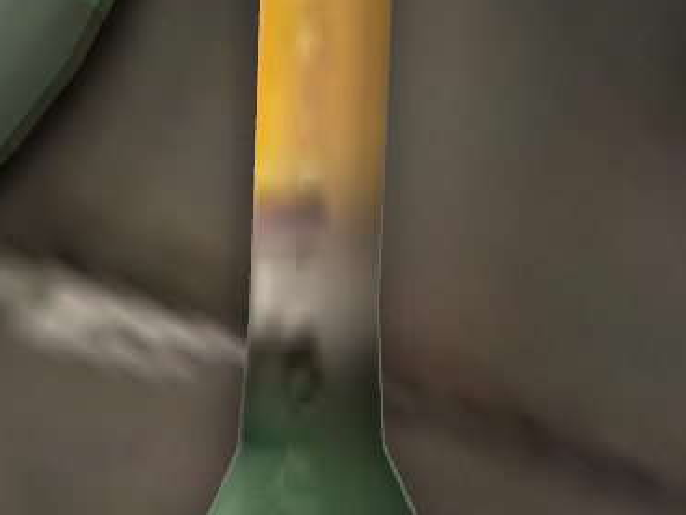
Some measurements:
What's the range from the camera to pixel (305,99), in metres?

About 0.079 meters

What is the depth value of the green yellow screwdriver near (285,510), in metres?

About 0.079 meters

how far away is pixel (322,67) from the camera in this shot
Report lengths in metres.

About 0.079 meters

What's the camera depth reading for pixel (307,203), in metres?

About 0.080 meters

